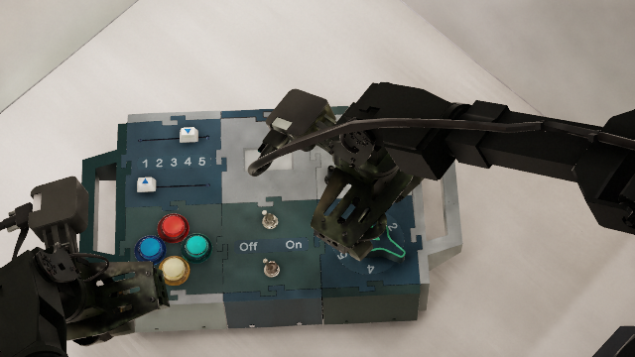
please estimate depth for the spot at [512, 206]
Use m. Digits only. 1.57
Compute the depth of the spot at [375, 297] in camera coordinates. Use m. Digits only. 1.44
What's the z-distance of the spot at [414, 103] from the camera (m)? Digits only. 1.16
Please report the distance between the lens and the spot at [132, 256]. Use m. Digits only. 1.46
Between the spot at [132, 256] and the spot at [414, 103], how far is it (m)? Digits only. 0.42
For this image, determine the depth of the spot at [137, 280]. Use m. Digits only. 1.26
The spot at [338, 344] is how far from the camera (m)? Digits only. 1.50
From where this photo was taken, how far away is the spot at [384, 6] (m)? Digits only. 1.69
